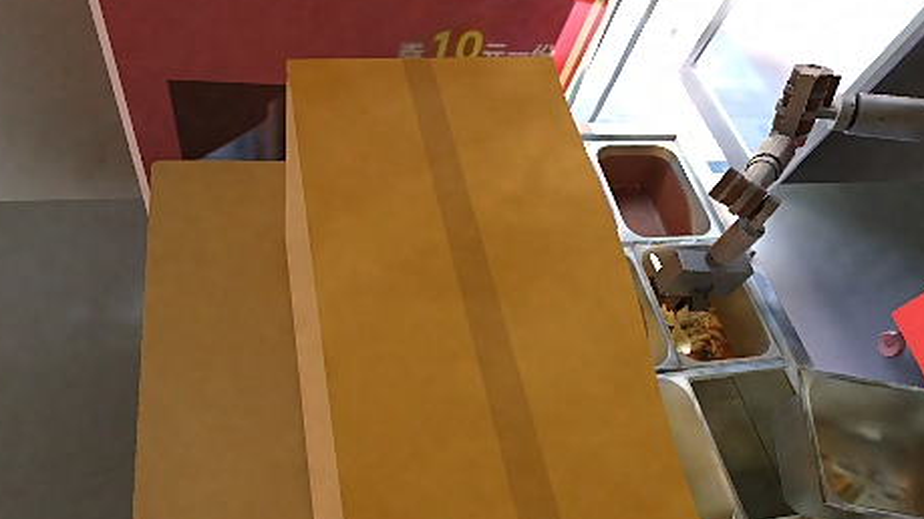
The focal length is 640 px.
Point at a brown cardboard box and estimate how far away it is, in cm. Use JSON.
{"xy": [542, 431], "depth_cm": 75.0}
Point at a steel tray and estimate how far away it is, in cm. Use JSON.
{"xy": [842, 437], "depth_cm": 132.1}
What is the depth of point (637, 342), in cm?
84.0
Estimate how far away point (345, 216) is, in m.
0.860
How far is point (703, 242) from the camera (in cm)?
155.1
